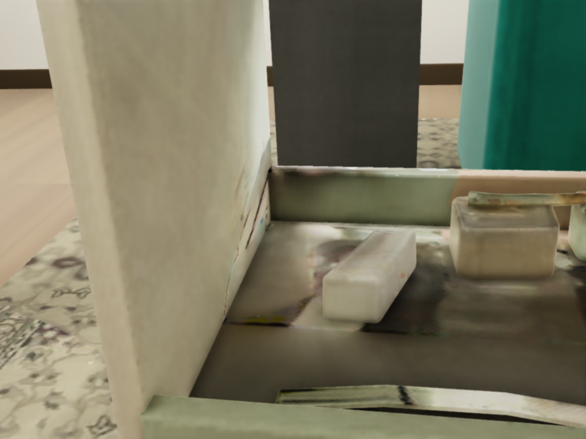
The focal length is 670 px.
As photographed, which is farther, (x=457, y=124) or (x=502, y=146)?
(x=457, y=124)

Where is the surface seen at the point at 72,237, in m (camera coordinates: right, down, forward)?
(-0.444, 0.036, 1.351)

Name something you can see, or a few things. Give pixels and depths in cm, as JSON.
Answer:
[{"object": "long thin strip", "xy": [376, 392], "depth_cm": 34.2}, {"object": "white rectangular block", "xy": [364, 298], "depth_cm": 41.9}]

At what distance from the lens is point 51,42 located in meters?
0.234

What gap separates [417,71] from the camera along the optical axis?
0.628 meters

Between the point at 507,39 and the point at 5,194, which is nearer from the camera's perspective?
the point at 507,39

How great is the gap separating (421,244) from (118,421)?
0.933 ft

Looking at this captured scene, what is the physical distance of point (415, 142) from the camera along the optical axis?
0.657m

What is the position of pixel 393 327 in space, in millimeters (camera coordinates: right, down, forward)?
(62, 67, 413)

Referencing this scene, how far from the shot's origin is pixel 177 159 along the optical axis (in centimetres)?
33.1

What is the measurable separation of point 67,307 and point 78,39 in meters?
0.946

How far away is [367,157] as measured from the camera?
671mm

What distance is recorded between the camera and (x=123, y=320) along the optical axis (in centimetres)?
28.0

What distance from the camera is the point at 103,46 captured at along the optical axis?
248mm

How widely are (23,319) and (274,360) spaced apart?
31.98 inches

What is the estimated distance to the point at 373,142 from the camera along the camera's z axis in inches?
26.11

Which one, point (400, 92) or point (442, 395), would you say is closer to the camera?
point (442, 395)

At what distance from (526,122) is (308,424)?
92.3cm
